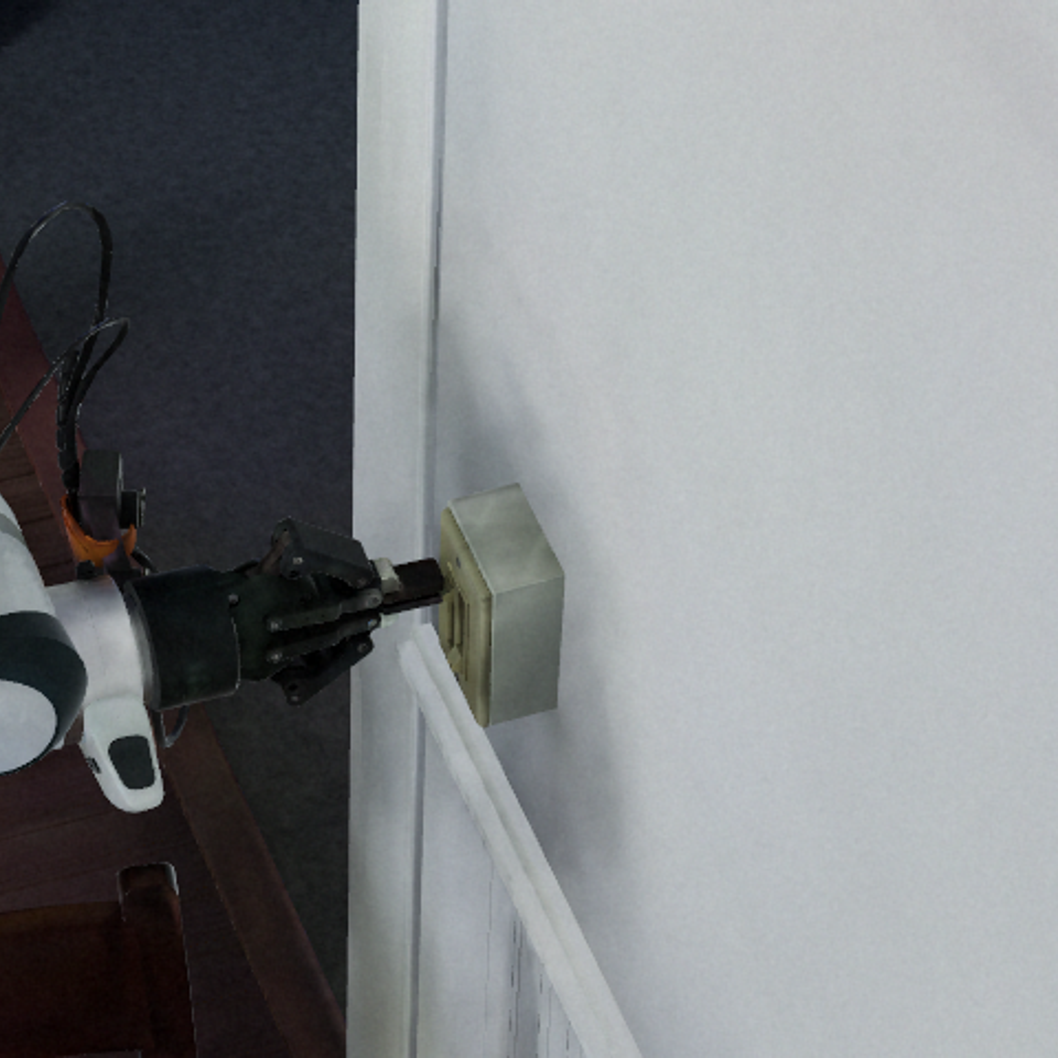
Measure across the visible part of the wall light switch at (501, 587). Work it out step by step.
Actual span: about 13.5 cm
Opposite edges: (501, 487), (501, 722)
Span in pixels = 722 - 487 = 235 px
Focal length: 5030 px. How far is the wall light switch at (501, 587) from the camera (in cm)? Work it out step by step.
Depth = focal length * actual span / span in pixels = 5030 * 13.5 / 235 = 289.0 cm
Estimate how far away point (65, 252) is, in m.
4.666
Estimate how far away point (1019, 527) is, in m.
2.100
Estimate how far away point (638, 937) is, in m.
2.806
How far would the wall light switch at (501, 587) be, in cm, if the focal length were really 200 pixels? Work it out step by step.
Depth = focal length * actual span / span in pixels = 200 * 13.5 / 235 = 11.5 cm
